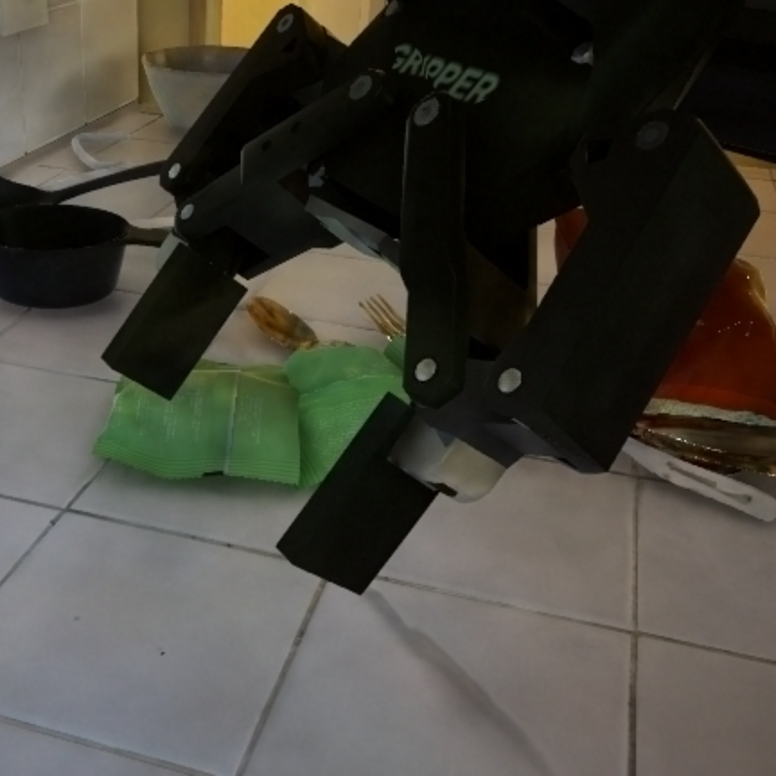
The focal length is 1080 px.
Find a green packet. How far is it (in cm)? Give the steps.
Position in the image: (211, 424)
Endpoints: (109, 416), (297, 424)
Size in pixels = sqrt((297 - 109)**2 + (424 - 416)**2) = 188 px
Actual size ~ 8.3 cm
Depth = focal length * actual size / size in pixels = 1080 * 8.3 / 188 = 47.7 cm
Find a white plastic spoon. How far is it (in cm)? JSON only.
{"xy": [690, 482], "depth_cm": 46.3}
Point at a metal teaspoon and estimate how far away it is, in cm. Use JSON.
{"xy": [264, 317], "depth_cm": 59.6}
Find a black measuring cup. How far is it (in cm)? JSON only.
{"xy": [74, 255], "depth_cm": 59.7}
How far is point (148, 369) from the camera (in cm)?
27.9
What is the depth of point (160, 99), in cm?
98.5
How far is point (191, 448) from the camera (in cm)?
46.8
